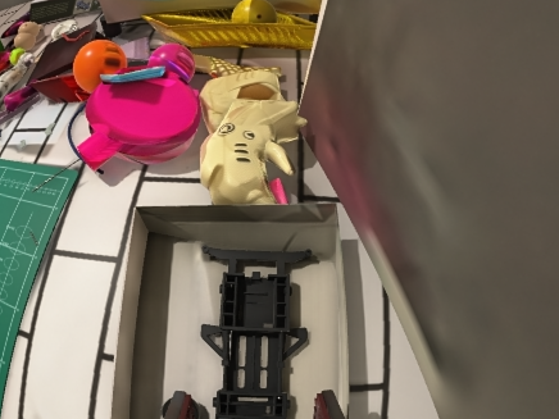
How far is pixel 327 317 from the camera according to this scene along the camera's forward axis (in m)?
0.212

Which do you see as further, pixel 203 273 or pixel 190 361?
pixel 203 273

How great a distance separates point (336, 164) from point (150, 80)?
0.622 feet

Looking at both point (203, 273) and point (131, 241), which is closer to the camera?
point (131, 241)

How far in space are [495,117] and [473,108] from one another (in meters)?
0.012

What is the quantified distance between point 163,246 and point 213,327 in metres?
0.075

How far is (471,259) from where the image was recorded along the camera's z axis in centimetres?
14.0

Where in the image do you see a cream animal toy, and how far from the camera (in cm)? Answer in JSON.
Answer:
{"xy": [266, 123], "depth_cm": 23.7}

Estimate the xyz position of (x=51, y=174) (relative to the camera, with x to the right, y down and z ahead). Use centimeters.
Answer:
(-22.5, -3.3, 24.3)

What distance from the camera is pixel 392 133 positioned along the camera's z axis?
0.575 feet

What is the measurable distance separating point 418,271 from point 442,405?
11.0cm

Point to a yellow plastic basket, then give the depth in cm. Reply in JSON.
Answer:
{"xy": [212, 19], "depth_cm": 36.3}

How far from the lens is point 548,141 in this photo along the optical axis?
0.086m

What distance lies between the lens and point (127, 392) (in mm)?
164

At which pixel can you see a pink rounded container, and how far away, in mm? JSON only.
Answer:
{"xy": [146, 117], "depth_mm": 238}

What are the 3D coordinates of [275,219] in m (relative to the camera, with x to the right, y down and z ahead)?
(-0.003, 0.007, 0.213)

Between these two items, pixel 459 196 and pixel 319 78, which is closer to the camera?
pixel 459 196

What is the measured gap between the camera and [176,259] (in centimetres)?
22.1

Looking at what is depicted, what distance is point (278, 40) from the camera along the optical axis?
347mm

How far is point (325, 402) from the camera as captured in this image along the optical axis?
112mm
